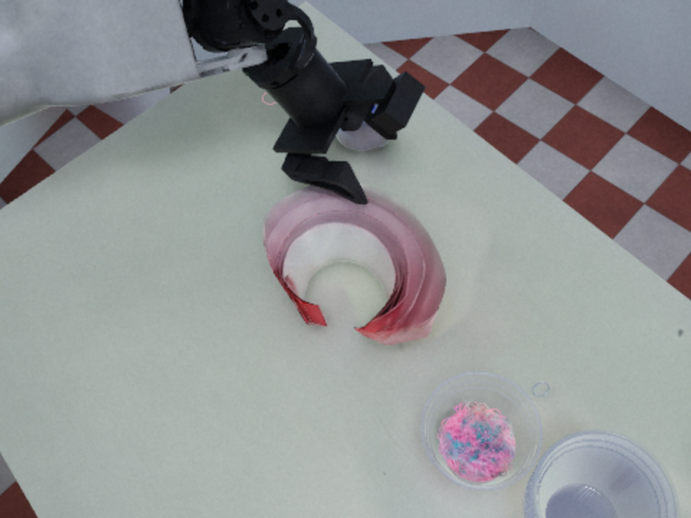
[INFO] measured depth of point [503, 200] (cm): 76.2
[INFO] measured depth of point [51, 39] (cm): 50.3
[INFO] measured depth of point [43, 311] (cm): 75.8
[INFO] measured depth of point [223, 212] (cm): 79.5
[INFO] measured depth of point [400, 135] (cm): 82.0
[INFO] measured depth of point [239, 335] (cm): 71.9
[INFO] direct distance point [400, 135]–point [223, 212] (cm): 22.3
